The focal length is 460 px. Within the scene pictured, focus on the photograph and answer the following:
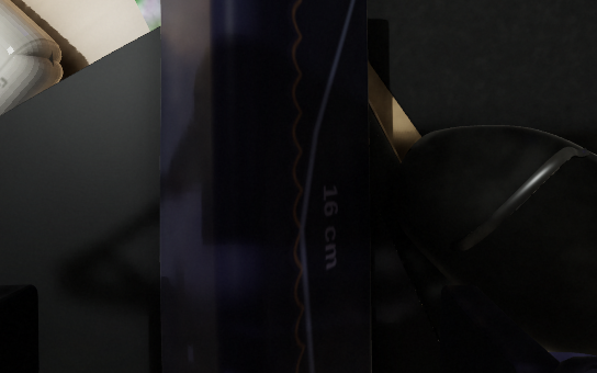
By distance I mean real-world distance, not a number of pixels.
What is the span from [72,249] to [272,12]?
10.6 cm

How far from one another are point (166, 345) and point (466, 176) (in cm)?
10.6

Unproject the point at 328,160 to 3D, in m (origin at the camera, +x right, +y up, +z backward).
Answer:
(0.008, 0.007, -0.125)

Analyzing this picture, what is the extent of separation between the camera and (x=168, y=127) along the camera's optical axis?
0.138 meters

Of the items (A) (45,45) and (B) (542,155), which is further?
(A) (45,45)

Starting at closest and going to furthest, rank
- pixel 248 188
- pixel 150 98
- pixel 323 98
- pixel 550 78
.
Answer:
1. pixel 248 188
2. pixel 323 98
3. pixel 150 98
4. pixel 550 78

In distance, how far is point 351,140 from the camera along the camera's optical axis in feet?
0.449

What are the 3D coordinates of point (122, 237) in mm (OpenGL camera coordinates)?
(-58, -17, -156)

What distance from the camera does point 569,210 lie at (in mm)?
132

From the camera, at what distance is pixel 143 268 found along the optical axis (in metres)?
0.157

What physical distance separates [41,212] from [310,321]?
9.7 centimetres

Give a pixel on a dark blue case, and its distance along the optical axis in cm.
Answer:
[263, 314], 10.3 cm

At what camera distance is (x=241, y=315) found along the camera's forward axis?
100 mm

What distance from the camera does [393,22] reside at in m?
0.173

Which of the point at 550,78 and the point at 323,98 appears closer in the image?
the point at 323,98

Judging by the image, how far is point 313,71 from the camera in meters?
0.117

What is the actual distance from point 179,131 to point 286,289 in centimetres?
5.1

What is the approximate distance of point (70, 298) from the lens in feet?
0.519
